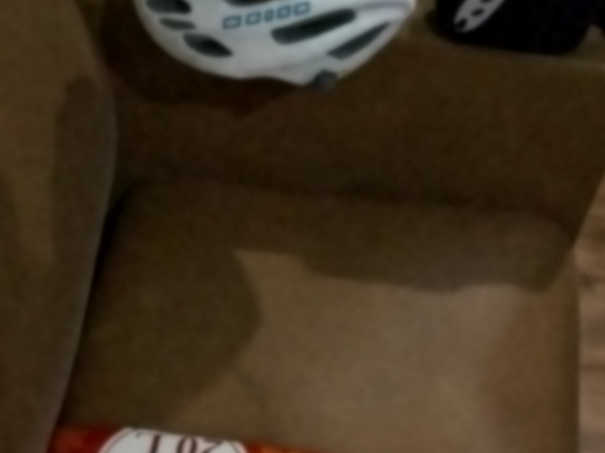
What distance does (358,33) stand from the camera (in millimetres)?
984

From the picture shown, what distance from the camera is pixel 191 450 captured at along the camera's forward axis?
1.119m

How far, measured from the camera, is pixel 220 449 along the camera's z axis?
1118mm

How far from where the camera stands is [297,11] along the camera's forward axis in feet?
3.137

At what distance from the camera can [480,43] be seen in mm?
1124

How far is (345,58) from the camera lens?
0.997 meters

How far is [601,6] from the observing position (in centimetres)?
110.6

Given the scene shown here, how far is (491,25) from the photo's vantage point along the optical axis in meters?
1.111
